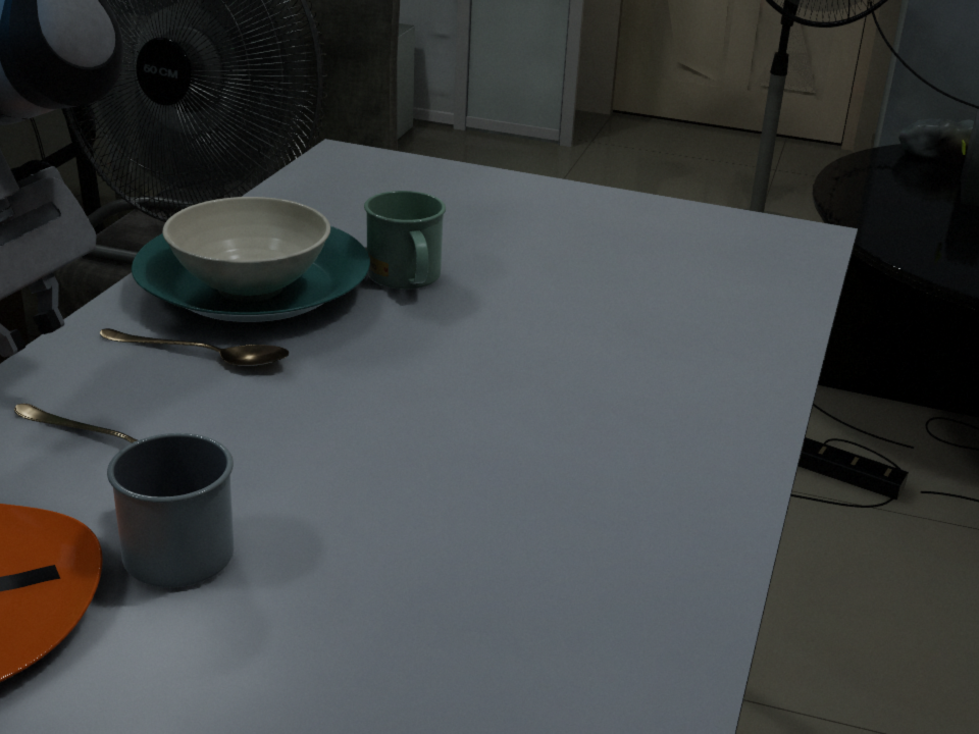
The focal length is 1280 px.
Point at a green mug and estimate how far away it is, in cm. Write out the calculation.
Location: (413, 216)
Opposite edges: (367, 240), (442, 240)
Span in the image = 442 − 367 = 75 px
Real span ≈ 8.1 cm
Depth = focal length × real span ÷ span in the image = 1280 × 8.1 ÷ 75 = 138.2 cm
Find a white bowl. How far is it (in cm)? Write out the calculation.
Location: (243, 255)
Opposite edges: (171, 249), (322, 249)
Span in the image = 322 − 171 = 151 px
Real span ≈ 14.8 cm
Depth = focal length × real span ÷ span in the image = 1280 × 14.8 ÷ 151 = 125.5 cm
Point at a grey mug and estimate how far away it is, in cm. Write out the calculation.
Location: (185, 474)
Opposite edges: (170, 433), (170, 588)
Span in the image = 588 − 433 = 155 px
Real span ≈ 11.6 cm
Depth = focal length × real span ÷ span in the image = 1280 × 11.6 ÷ 155 = 95.8 cm
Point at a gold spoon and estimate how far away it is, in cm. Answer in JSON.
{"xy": [22, 410], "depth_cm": 112.6}
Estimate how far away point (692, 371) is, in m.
1.271
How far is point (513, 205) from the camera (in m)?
1.623
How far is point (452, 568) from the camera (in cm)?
97.6
